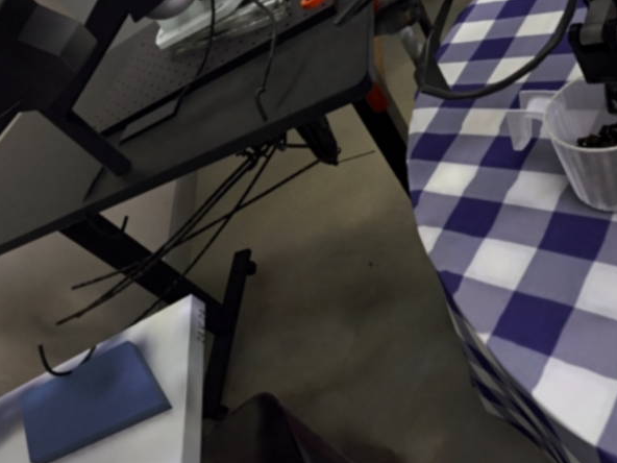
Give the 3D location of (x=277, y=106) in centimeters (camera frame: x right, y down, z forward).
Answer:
(-3.1, -12.7, 46.3)

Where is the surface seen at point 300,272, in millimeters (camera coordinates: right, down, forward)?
(-26, 143, 1599)

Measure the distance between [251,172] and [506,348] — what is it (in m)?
1.917

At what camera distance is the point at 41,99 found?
0.946ft

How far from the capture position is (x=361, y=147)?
1.840 metres

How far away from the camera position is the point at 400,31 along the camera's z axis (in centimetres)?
57.9

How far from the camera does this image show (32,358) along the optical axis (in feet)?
3.943

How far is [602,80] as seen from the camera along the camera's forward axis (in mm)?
299

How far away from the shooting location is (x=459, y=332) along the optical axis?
1.487 feet

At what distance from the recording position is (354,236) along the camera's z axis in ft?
5.129

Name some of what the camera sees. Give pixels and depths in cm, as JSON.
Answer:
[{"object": "blue box", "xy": [65, 414], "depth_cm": 55.0}, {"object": "clear plastic measuring cup", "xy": [566, 122], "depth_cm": 36.5}]

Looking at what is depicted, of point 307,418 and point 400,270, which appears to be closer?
point 307,418

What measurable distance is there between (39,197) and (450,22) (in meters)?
1.917

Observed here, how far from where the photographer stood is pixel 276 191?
197.4 cm

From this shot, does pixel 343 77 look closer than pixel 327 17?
Yes

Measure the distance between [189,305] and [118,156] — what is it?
0.201 m

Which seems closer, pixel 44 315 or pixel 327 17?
pixel 327 17

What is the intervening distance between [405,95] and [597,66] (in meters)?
1.684
